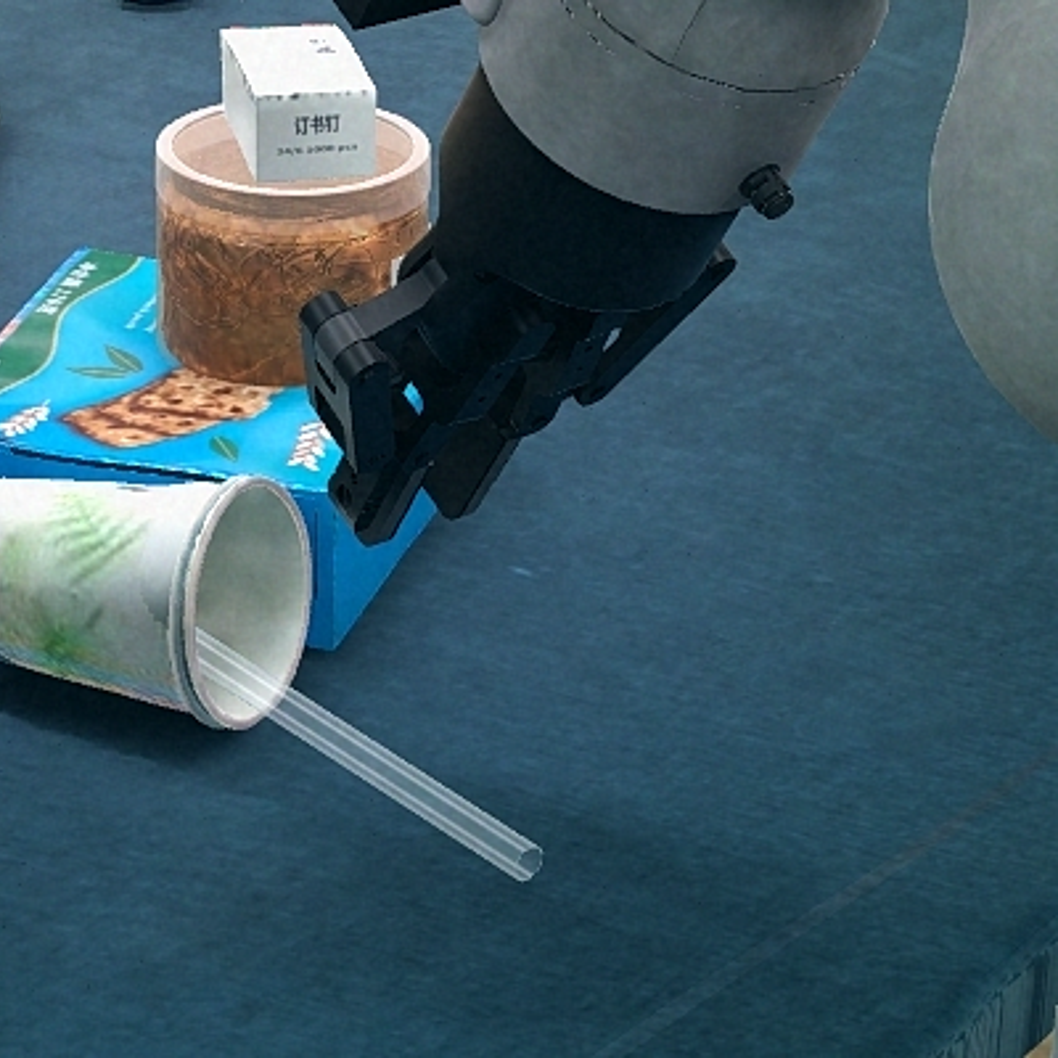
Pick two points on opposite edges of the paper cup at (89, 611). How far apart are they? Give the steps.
Physical size ≈ 5.8 cm
Endpoints: (83, 684), (100, 481)
Size in pixels = √((100 - 83)² + (684 - 481)²) = 204 px
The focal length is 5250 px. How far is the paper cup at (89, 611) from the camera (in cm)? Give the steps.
Depth = focal length · physical size / size in pixels = 5250 · 5.8 / 204 = 149.3 cm
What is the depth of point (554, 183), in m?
1.28
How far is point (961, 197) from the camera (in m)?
0.92
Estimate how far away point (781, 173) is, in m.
1.28
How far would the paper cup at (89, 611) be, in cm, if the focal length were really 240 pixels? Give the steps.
Depth = focal length · physical size / size in pixels = 240 · 5.8 / 204 = 6.8 cm
